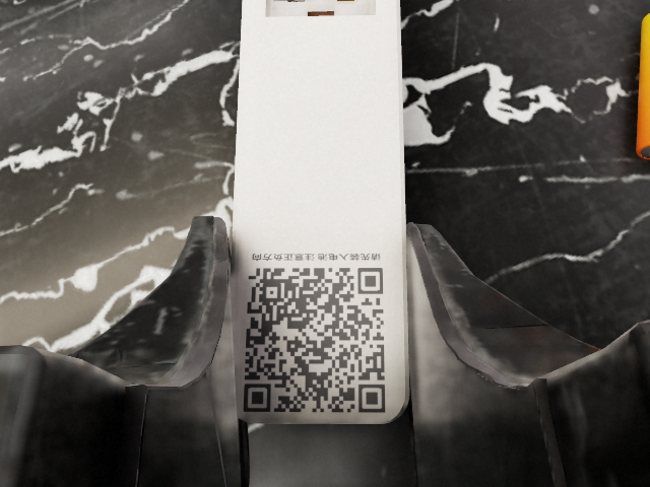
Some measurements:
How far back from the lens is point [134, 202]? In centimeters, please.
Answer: It's roughly 19.1 cm from the lens.
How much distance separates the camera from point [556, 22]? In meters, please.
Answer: Point [556, 22] sits about 0.206 m away.
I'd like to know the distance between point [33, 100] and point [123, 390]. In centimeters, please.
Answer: ~17.9 cm
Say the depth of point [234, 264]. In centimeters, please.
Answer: Maybe 13.6 cm.
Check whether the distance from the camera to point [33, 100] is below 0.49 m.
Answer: Yes
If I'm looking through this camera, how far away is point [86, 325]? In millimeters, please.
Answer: The depth is 180 mm.
